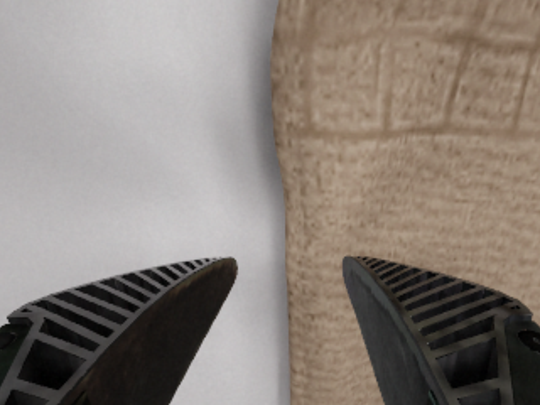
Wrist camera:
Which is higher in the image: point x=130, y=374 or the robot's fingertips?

the robot's fingertips

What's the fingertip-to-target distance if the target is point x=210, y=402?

roughly 11.0 centimetres

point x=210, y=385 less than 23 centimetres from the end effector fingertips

yep

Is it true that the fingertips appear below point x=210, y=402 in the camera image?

nope

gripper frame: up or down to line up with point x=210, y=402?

down

